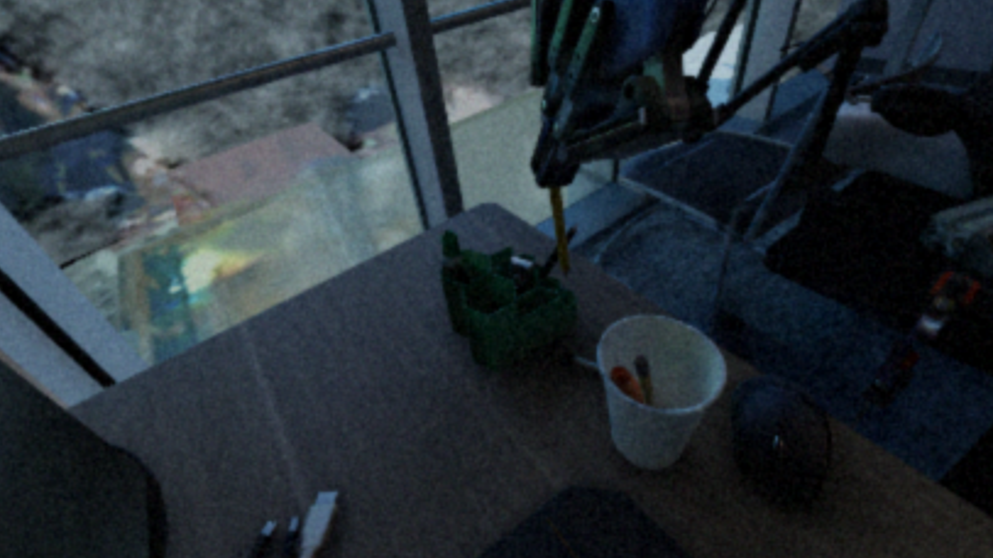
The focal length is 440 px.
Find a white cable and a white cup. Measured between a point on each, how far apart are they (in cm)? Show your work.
White cable: at (319, 539), depth ≈ 34.5 cm
White cup: at (666, 348), depth ≈ 36.9 cm
Difference in the image plane ≈ 31.7 cm
Depth difference = 36.9 - 34.5 = 2.4 cm
Total distance = sqrt(difference in the image plane^2 + depth difference^2) = sqrt(31.7^2 + 2.4^2) = 31.8 cm
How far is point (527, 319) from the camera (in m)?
0.44
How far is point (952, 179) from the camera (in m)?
0.57
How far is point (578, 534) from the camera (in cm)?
31.3
